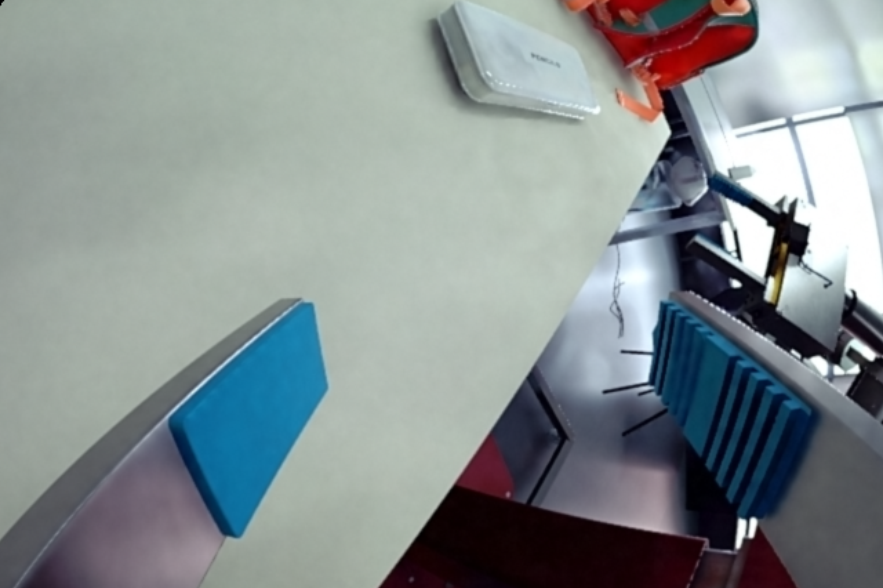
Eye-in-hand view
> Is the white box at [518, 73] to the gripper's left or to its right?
Right
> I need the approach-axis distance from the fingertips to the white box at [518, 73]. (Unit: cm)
24.1 cm
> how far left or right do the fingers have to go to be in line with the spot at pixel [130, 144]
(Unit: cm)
15.6 cm to the left
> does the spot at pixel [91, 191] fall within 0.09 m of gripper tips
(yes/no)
No
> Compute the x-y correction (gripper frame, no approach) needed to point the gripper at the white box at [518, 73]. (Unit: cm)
2.8 cm to the right, then 12.0 cm up
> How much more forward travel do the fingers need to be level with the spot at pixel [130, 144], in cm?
6.2 cm
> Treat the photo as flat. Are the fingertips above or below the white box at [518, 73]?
Below
